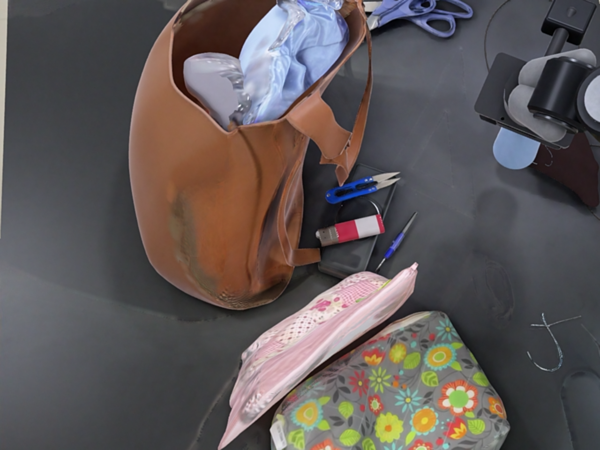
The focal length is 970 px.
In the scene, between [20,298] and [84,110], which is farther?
[84,110]

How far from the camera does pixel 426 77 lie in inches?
50.19

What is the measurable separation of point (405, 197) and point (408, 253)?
0.074 meters

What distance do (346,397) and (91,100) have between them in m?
0.530

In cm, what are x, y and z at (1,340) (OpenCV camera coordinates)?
(-36.4, 14.1, 117.8)

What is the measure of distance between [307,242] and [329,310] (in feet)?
0.412

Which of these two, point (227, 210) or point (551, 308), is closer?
point (227, 210)

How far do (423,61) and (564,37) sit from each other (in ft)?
1.164

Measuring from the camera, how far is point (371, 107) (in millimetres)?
1264

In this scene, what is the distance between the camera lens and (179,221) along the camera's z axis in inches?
41.51

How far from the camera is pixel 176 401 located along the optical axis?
3.749 ft

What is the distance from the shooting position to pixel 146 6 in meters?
1.332

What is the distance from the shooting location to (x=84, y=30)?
52.10 inches

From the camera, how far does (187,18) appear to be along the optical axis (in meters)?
1.126

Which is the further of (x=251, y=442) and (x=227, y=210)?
(x=251, y=442)

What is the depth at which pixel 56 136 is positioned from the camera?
50.00 inches

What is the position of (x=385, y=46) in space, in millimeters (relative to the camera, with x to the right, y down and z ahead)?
(114, -239, 1294)
